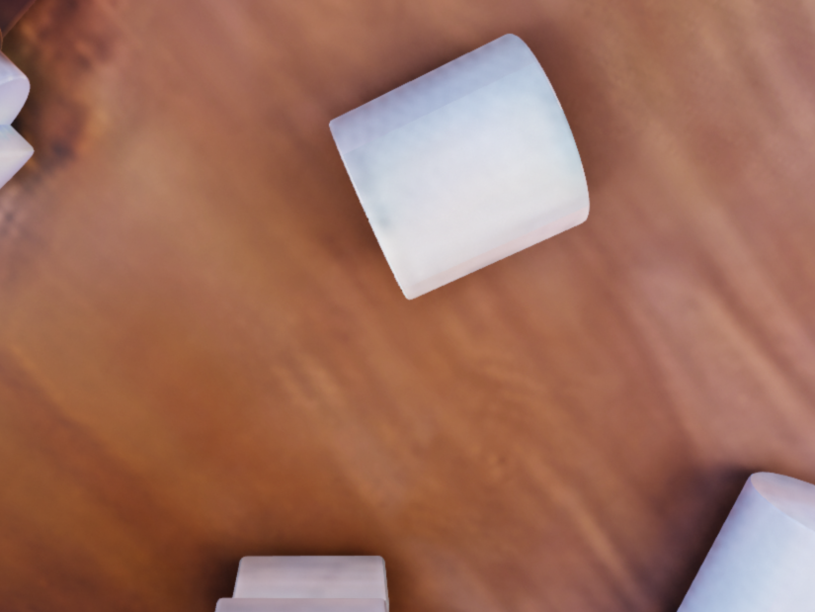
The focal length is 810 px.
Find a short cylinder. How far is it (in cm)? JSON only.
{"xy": [503, 174], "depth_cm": 10.9}
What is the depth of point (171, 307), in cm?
14.6
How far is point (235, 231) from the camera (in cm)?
14.2
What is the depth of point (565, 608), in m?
0.168
